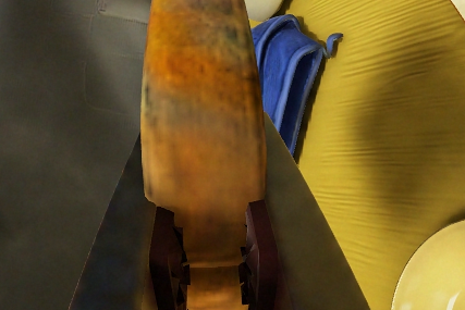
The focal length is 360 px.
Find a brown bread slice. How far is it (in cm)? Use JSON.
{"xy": [213, 195], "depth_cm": 4.3}
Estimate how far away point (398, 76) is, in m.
0.190
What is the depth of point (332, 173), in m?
0.239
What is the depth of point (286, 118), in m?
0.276
